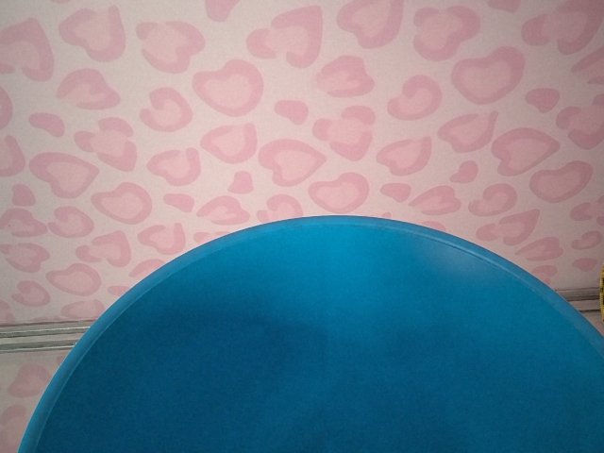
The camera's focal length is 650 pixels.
Judge whether pixel column 480, row 416 lies more than 0.06 m away from the camera. Answer yes or no.
=> yes
Measured from the camera, is pixel column 560, row 145 farther than pixel column 93, row 448? Answer yes or no.
=> yes
How far away does pixel column 263, row 255 sit from the point where this was shot in m? Leave out the unit.
=> 0.108
In this picture, how far from the camera is pixel column 491, row 287 in m? Leave out the unit.
=> 0.103
If you stretched a string from pixel column 480, row 416 straight to pixel column 263, row 255, how long would it be in m? Leave out the unit.
=> 0.055
How far would I have to move to get from pixel column 491, row 287 to pixel column 208, row 210 in a straight line in m? Leave out the unit.
=> 0.725
